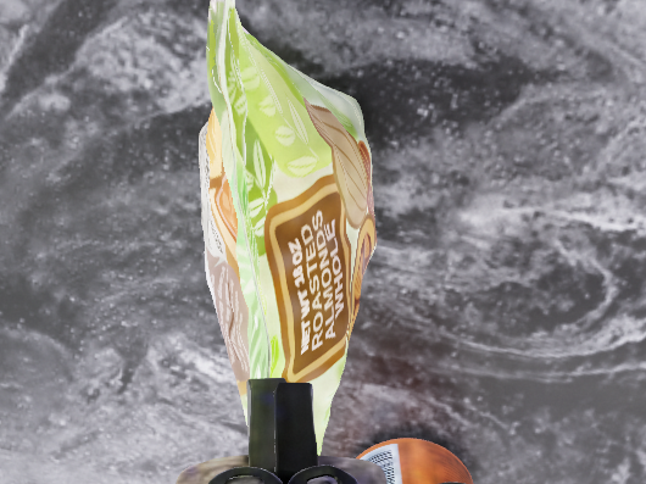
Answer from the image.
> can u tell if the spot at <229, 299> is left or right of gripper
The side of the gripper that the spot at <229, 299> is on is the left.
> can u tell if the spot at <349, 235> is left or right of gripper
The side of the gripper that the spot at <349, 235> is on is the right.
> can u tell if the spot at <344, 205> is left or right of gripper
The side of the gripper that the spot at <344, 205> is on is the right.
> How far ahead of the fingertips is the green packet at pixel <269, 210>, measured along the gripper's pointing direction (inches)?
In the pointing direction, the distance still to close between the jaws and the green packet at pixel <269, 210> is 2.9 inches.
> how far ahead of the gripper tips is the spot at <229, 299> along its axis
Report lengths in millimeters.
The remaining forward travel before the fingers are even with the spot at <229, 299> is 99 millimeters.
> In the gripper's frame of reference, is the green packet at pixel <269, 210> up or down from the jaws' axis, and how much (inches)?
In the tool frame, the vertical correction needed to align with the green packet at pixel <269, 210> is 1.0 inches up.
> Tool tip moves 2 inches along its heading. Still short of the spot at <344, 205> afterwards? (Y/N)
Y
